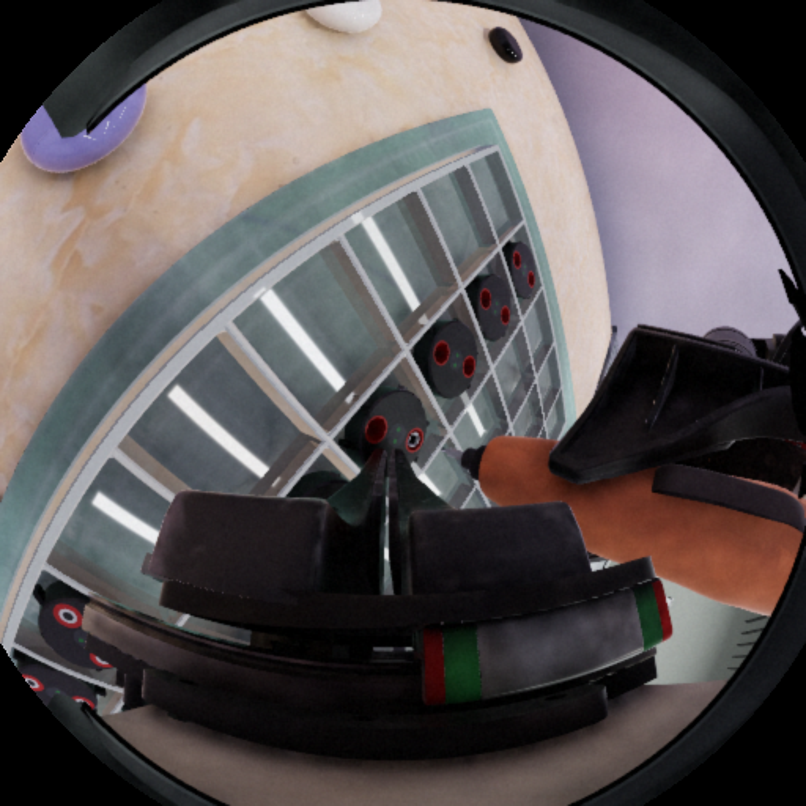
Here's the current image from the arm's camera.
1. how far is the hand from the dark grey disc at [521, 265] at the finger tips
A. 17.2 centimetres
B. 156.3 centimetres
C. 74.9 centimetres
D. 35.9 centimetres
A.
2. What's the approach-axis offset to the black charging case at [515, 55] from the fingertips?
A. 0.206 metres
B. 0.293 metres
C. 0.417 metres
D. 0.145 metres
B.
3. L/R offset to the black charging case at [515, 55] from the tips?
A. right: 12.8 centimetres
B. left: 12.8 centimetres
A.
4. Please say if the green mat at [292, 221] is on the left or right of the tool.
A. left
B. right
A.
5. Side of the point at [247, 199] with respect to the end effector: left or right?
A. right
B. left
B.
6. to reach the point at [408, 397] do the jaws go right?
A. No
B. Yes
B.
